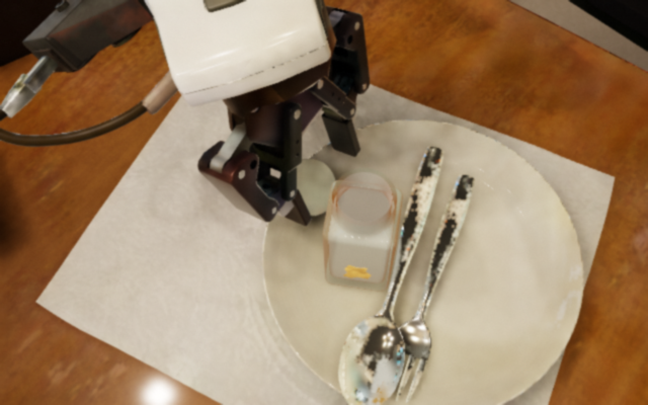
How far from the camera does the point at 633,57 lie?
1524 mm

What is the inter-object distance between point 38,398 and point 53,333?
0.145 ft

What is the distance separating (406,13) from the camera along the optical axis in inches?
22.33

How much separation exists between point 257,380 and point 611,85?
377mm

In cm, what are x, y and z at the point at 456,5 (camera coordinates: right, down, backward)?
(12.1, -18.0, -57.1)

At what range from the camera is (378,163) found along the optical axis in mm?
484

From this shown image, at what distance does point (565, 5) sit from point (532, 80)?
4.017 ft

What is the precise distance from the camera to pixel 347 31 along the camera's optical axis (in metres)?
0.383

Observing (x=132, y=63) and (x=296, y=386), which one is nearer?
(x=296, y=386)

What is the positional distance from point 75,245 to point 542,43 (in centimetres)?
42.4

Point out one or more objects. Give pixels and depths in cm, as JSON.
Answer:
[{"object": "fork", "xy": [448, 239], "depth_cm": 44.7}, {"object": "silver spoon", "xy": [378, 361], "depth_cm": 41.2}, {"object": "square glass spice jar", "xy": [370, 246], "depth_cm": 36.9}]

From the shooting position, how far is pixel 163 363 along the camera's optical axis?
16.82 inches

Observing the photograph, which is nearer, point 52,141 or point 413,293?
point 52,141

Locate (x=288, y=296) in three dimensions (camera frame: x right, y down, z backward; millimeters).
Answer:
(-25, 65, -432)

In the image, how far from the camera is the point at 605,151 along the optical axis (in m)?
0.499

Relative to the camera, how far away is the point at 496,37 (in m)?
0.553

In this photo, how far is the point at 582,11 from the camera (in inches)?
62.62

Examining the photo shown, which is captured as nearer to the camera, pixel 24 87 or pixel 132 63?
pixel 24 87
